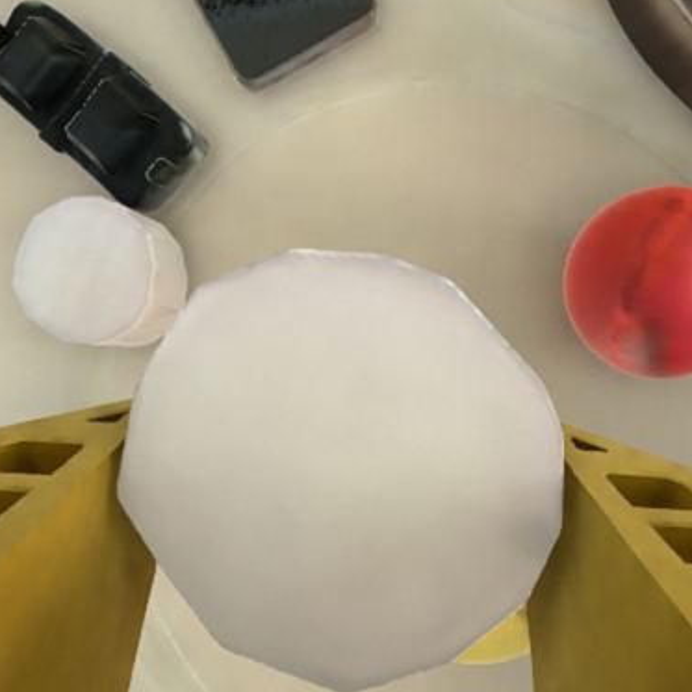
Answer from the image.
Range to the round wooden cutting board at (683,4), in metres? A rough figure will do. The depth is 0.20 m.
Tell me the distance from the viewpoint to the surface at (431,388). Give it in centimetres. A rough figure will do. Depth: 7 cm.
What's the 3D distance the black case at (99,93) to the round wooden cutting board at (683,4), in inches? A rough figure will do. About 10 in apart.
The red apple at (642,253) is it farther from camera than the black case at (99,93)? no
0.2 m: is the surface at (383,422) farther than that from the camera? no
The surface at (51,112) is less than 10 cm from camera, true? no
